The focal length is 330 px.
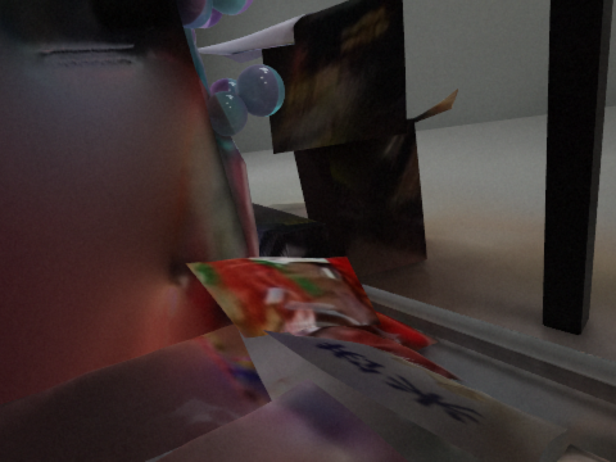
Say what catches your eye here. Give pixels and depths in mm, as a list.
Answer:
- red snack bags (266, 294): 282 mm
- packet (460, 413): 143 mm
- translucent ball (261, 84): 398 mm

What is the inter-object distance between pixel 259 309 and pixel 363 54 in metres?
0.423

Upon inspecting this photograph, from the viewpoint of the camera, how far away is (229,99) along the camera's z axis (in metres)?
0.384

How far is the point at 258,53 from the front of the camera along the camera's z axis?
0.715 meters

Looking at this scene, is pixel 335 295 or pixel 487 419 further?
pixel 335 295

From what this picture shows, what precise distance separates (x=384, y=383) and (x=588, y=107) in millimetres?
378

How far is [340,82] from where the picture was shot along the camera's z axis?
52.9 cm

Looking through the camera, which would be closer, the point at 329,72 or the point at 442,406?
the point at 442,406

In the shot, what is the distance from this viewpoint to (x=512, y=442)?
5.12 inches

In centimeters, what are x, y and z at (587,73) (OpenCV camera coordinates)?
(28.5, -16.0, 34.6)

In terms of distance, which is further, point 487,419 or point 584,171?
point 584,171

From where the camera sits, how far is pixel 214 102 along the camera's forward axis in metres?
0.382

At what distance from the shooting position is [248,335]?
0.829ft

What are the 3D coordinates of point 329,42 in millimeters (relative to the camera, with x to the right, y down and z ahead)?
(32, -293, 518)

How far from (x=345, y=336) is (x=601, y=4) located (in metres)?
0.393

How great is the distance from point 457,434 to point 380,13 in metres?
0.526

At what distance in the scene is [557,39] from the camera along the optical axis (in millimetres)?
352

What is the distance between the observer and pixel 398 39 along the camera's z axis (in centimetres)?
47.9
